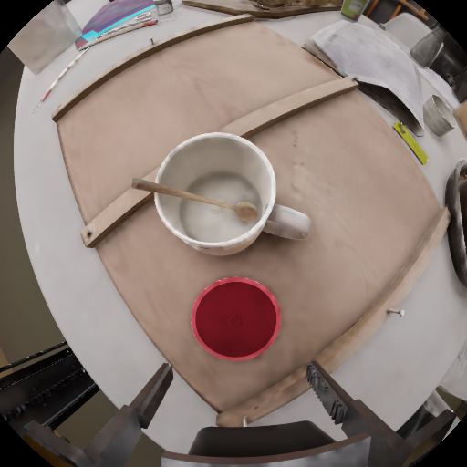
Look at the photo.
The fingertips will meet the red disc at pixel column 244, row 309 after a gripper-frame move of 1 cm to the right, 3 cm up and 8 cm forward.
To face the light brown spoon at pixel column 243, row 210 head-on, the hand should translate 1 cm to the right and 13 cm up.
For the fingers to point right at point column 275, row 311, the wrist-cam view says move up.
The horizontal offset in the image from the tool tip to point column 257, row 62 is 3 cm to the right.
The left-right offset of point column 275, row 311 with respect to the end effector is 4 cm to the right.
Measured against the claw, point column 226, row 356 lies left.
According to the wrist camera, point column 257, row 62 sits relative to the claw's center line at 38 cm up.
